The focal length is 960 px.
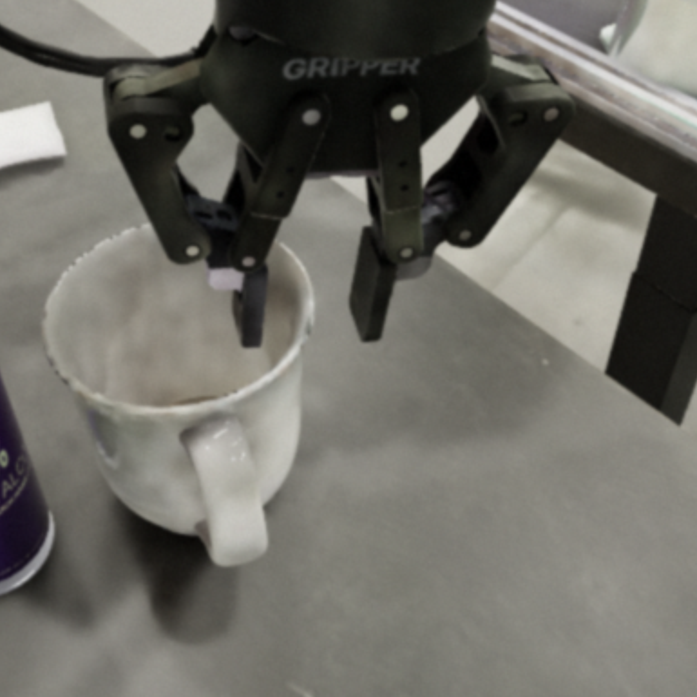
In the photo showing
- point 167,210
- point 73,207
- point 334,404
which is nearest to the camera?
point 167,210

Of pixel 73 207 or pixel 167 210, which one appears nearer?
pixel 167 210

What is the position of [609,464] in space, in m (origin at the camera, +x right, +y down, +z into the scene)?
(0.100, 0.044, 0.401)

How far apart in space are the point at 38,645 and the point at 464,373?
0.676 ft

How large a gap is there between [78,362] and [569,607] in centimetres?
19.2

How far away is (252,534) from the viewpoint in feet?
0.975

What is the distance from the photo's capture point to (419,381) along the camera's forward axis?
42.8 cm

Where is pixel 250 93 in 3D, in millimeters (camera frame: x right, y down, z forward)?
(-27, -70, 258)

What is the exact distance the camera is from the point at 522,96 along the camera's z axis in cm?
28.1

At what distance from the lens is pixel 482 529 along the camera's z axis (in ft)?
1.245

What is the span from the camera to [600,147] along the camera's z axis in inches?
27.56

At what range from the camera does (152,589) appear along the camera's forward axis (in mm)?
358

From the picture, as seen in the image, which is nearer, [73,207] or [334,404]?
[334,404]

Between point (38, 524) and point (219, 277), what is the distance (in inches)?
4.75

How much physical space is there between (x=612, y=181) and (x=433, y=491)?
64.20 inches

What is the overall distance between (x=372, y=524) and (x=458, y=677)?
0.208 feet

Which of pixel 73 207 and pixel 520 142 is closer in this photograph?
pixel 520 142

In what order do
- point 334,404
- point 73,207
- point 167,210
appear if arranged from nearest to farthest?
point 167,210 < point 334,404 < point 73,207

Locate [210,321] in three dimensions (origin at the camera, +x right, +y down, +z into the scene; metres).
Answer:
(-0.055, -0.011, 0.380)

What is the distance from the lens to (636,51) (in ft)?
2.231

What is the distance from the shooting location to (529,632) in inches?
13.89

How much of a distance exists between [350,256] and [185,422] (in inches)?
7.96

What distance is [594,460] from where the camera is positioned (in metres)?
0.402
